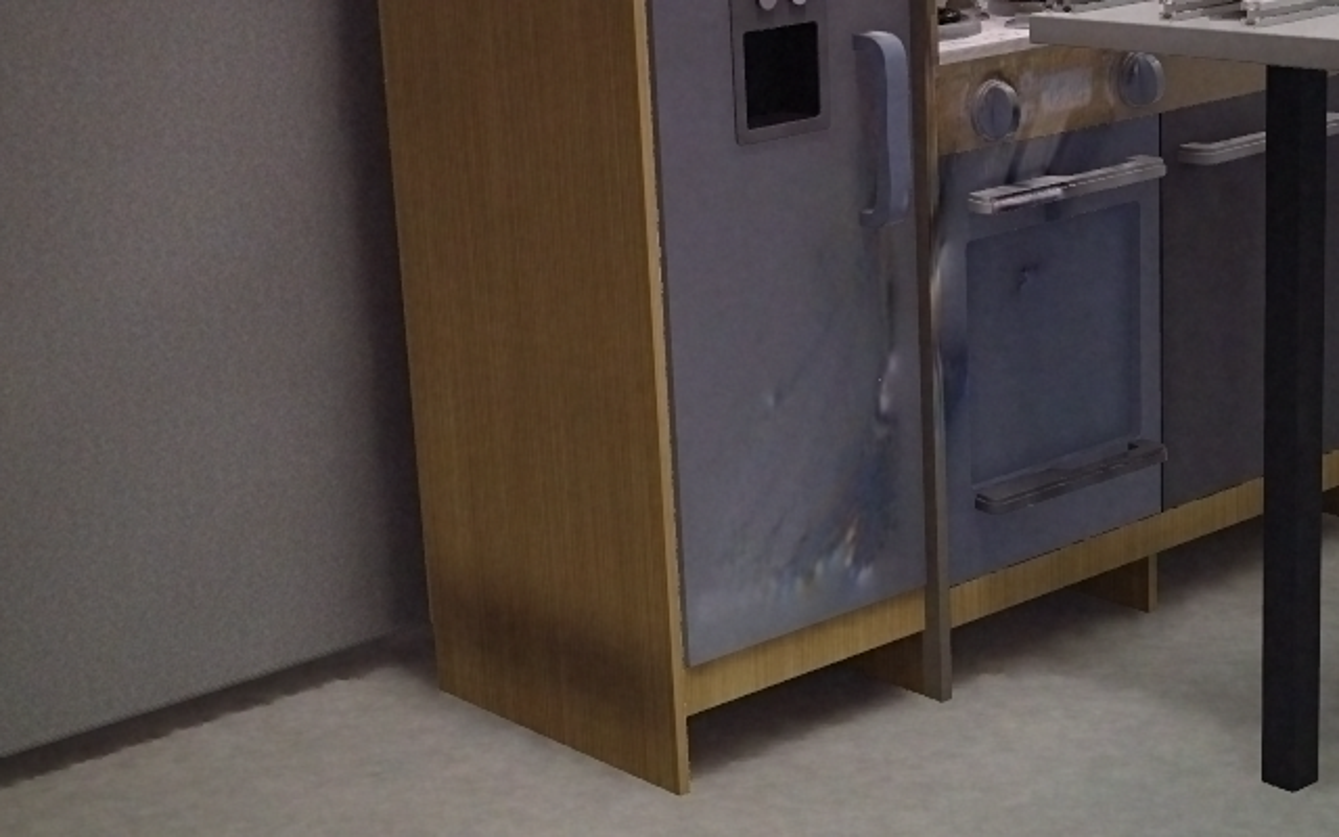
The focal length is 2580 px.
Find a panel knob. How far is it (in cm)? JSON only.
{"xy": [999, 114], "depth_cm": 230.1}
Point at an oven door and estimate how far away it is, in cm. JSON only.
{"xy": [1009, 291], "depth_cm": 239.0}
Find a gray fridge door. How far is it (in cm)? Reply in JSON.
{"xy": [842, 532], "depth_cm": 230.5}
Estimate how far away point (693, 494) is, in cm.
218.4
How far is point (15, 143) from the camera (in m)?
2.224
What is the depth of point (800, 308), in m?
2.225
